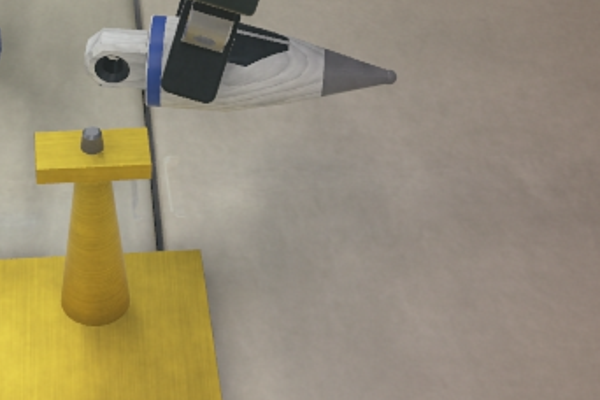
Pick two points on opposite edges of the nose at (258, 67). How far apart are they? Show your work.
Physical size ≈ 12.1 cm
Edges: (84, 55), (396, 78)
Size in the image = √((396 − 84)² + (78 − 55)²) = 313 px
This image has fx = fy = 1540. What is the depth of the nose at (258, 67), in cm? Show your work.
Depth = focal length × physical size / size in the image = 1540 × 12.1 / 313 = 59.5 cm
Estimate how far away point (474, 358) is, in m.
0.609
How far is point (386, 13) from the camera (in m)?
0.778
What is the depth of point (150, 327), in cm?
60.7
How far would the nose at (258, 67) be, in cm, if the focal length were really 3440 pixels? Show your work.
Depth = focal length × physical size / size in the image = 3440 × 12.1 / 313 = 133.0 cm
